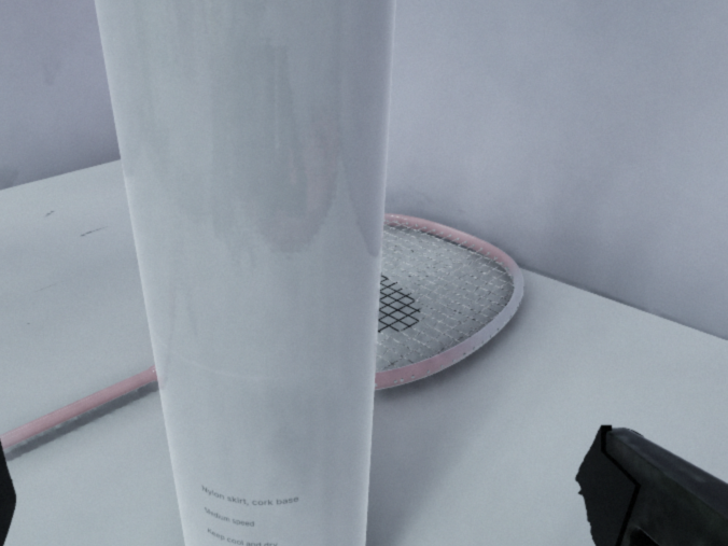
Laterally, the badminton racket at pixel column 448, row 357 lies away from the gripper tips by 3.0 in right.
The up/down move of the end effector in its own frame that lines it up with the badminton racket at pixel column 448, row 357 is 4.7 in down.
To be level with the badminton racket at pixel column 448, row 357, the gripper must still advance 8.2 in.
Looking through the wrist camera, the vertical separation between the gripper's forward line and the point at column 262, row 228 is 0.9 in up.
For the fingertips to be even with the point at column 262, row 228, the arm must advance 1.9 in.
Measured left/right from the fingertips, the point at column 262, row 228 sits 0.3 in left.
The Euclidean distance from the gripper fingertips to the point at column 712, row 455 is 10.8 in.
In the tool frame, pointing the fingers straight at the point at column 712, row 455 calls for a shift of 7.5 in right and 5.2 in down.
